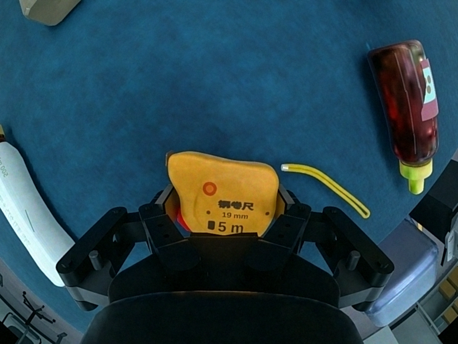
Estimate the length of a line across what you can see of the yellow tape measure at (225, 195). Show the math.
Physical size ~ 6.8 cm
Opposite edges: (176, 189), (275, 201)
Size in pixels = sqrt((275 - 176)**2 + (201 - 189)**2) = 100 px
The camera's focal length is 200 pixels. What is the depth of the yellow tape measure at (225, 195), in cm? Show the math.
Depth = focal length * physical size / size in pixels = 200 * 6.8 / 100 = 13.6 cm
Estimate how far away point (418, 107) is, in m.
0.111
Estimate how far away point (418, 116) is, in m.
0.114
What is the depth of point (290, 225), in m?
0.084
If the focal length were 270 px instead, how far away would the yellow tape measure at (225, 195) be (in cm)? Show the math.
Depth = focal length * physical size / size in pixels = 270 * 6.8 / 100 = 18.4 cm
